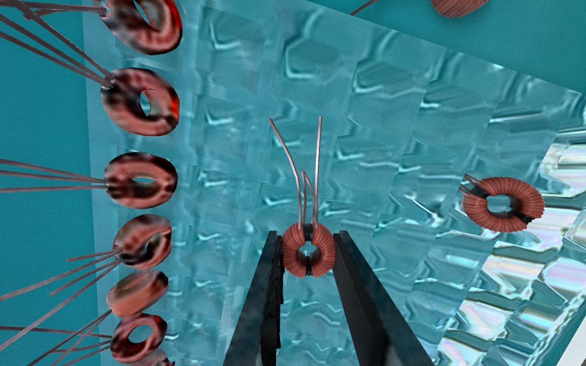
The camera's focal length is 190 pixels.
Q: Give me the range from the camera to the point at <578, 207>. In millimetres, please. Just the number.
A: 98
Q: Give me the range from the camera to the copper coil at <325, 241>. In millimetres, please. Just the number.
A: 85
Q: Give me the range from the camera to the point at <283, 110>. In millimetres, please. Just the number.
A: 86
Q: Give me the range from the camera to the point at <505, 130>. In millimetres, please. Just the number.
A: 99
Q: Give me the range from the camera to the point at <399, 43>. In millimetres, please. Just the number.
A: 80
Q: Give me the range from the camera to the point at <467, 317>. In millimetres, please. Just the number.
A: 122
